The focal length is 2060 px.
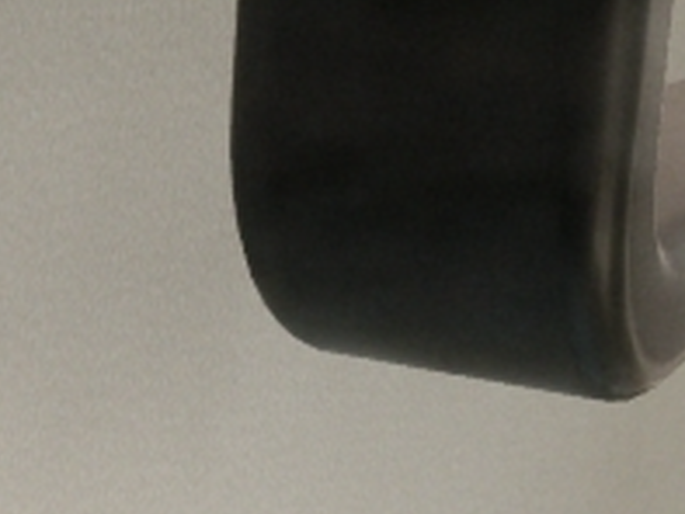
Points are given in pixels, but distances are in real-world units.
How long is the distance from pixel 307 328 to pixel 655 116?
0.069ft

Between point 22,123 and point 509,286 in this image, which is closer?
point 509,286

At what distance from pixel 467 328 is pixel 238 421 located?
114.0 cm

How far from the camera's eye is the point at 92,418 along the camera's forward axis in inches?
41.74

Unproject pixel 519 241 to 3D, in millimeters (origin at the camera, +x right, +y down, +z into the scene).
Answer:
(8, -1, 92)

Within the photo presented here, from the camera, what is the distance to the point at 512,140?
9.0cm

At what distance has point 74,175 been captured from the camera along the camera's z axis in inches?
39.64

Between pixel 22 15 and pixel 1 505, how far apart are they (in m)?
0.23

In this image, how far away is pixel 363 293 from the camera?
98 mm

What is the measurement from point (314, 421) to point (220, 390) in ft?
0.51

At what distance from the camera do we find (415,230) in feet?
0.31

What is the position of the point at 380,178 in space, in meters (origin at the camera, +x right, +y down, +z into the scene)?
(0.002, -0.004, 0.093)

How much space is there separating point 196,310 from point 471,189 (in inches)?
42.03

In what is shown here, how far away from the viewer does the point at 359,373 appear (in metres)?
1.41

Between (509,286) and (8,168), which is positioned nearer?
(509,286)

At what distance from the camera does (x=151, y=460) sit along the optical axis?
1.13 meters

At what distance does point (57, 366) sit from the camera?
1.02 m

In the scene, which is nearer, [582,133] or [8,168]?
[582,133]

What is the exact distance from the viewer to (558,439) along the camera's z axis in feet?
6.27

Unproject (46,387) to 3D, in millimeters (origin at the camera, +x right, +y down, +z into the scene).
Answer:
(-145, 64, 1012)
